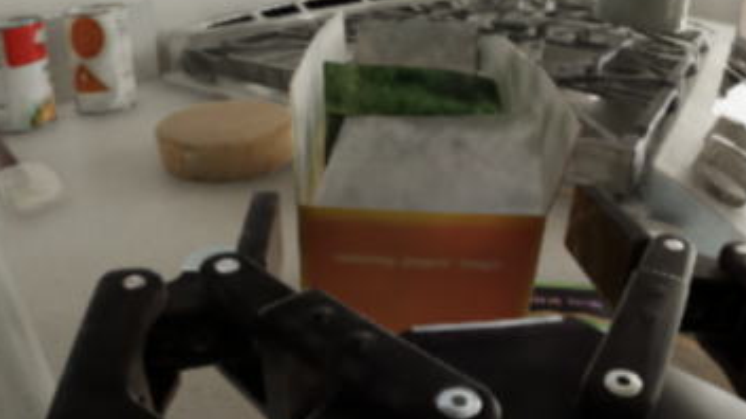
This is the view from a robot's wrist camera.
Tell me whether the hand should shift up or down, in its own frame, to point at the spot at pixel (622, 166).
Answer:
Down
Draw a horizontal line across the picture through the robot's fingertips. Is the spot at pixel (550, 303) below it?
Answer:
Yes
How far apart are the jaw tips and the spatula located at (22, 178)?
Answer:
About 35.7 cm
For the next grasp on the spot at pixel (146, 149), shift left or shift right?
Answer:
Left
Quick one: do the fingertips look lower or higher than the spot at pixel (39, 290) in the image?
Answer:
Higher
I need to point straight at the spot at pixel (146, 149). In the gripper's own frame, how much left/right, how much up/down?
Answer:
Left by 18.2 cm, down by 8.5 cm
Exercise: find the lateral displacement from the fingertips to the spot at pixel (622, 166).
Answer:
Right by 17.7 cm
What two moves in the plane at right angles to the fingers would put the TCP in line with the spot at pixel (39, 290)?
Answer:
Left by 18.9 cm, down by 9.6 cm
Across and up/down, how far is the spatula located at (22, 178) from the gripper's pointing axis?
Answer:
Left by 26.7 cm, down by 8.3 cm
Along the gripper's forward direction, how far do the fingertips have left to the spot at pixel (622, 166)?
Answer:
About 16.8 cm
